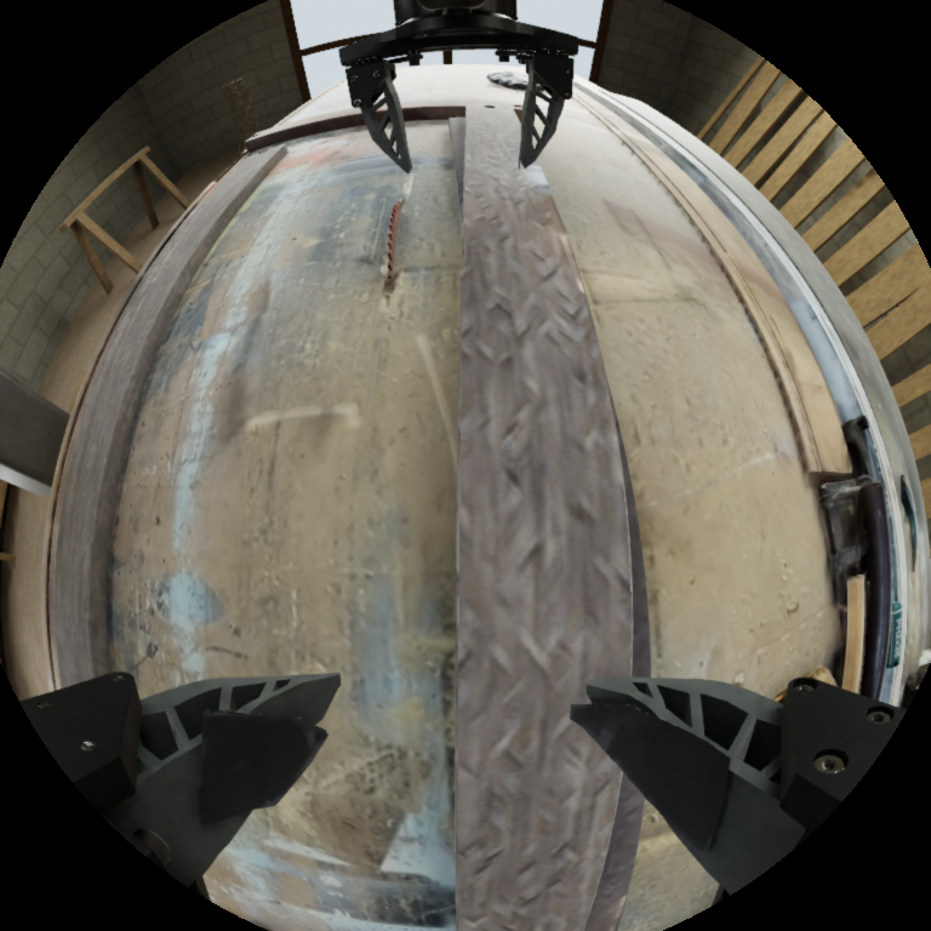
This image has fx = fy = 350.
Q: I want to know the distance between the gripper fingertips and the long tan moulding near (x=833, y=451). [centimeters] Roughly is fine.
A: Distance from the claw tips to the long tan moulding is estimated at 33 cm.
Q: Give me the in-plane correction for aiming the gripper at the dark metal clamp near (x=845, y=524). [centimeters] Roughly is fine.
A: The end effector points straight at the dark metal clamp after shifting 31 cm right and 4 cm up.
Q: Can you confirm the jaws are lined up with the grey plank near (x=524, y=638) to within 4 cm?
A: Yes.
Q: whats the distance to the point at (x=398, y=451) from the gripper fingers
[centimeters] Roughly is fine.
A: The point at (x=398, y=451) sits 13 cm from the gripper's fingertips.
Q: Where does the point at (x=326, y=503) lie vertically with respect to the gripper's line of approach, according to the wrist camera in centimeters? Roughly is fine.
A: According to the wrist camera, the point at (x=326, y=503) sits relative to the claw's center line at 6 cm up.
